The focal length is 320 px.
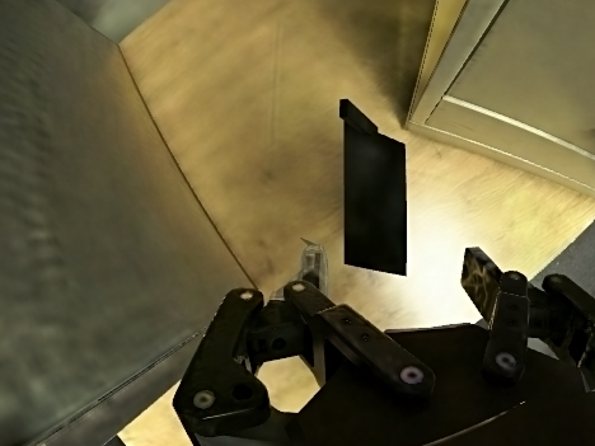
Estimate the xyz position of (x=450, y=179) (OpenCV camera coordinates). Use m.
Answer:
(0.175, -0.048, 0.339)

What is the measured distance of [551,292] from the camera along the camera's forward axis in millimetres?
98

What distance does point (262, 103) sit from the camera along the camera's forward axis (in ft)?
1.247

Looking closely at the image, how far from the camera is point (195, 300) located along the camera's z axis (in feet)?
0.851

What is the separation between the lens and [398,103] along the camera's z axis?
34.8 centimetres

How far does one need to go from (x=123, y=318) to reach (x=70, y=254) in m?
0.051

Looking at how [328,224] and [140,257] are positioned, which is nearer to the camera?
[140,257]

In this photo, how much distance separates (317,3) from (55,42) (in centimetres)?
33.4

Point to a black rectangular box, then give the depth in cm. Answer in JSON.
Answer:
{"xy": [378, 184], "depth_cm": 21.5}

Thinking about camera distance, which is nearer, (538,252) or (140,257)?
(140,257)

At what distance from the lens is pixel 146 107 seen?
1.343ft

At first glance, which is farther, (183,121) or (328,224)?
(183,121)

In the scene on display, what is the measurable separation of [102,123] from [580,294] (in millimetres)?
382

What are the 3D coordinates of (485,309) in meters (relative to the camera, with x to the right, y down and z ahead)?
(0.080, 0.040, 0.121)

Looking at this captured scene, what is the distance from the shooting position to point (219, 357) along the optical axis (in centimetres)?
8.3

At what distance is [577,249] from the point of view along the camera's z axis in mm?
1046

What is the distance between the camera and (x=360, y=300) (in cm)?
36.5

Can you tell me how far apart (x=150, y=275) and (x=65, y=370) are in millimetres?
115
